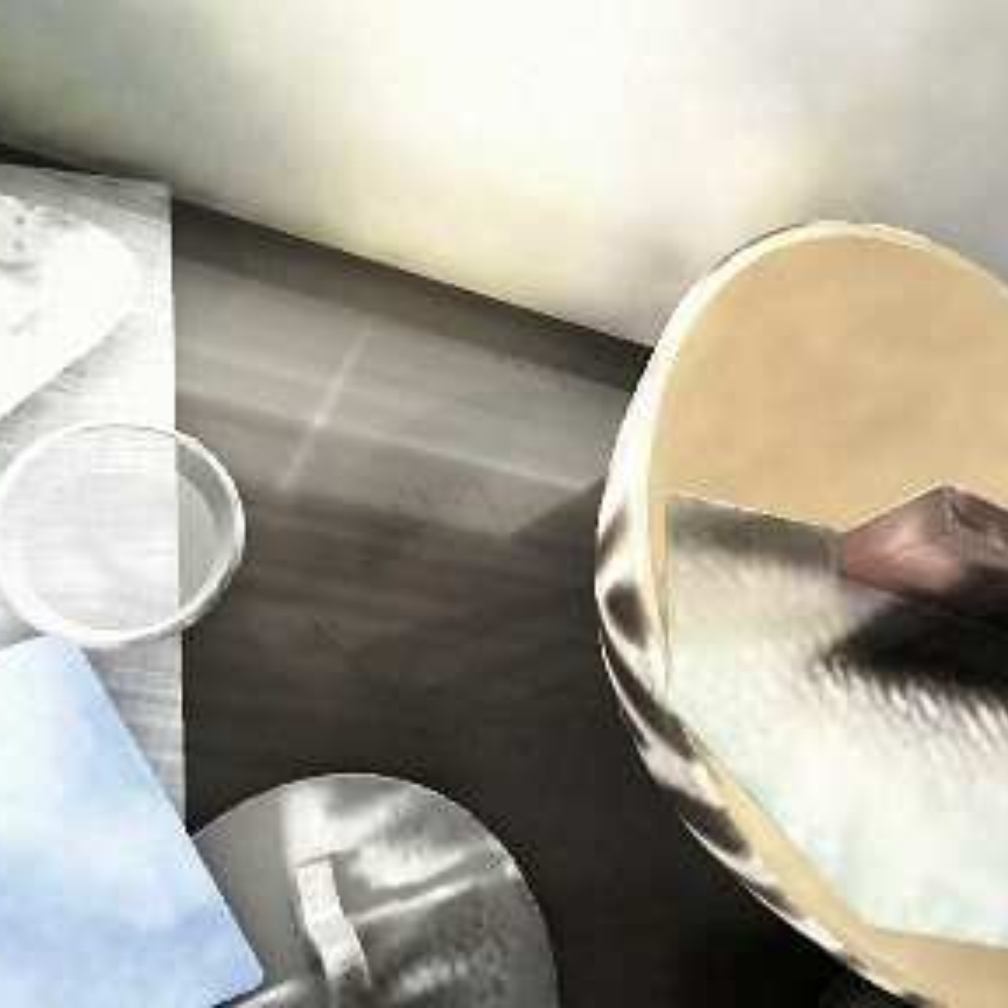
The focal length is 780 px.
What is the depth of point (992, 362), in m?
0.370
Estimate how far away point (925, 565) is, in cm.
24.0
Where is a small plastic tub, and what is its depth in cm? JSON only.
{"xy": [166, 509], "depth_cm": 34.7}
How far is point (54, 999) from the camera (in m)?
0.265
